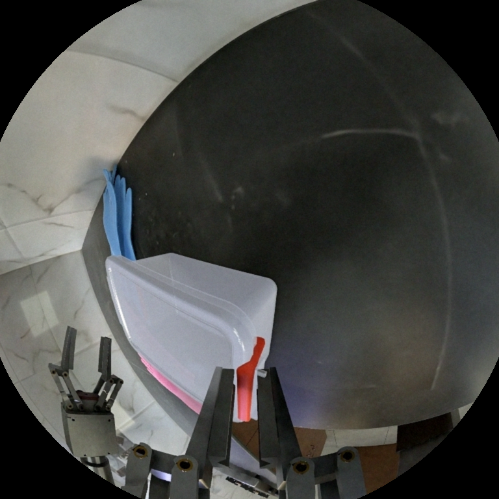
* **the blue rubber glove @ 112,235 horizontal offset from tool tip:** left: 28.1 cm
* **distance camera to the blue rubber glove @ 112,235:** 31.6 cm
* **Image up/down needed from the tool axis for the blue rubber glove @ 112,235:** up
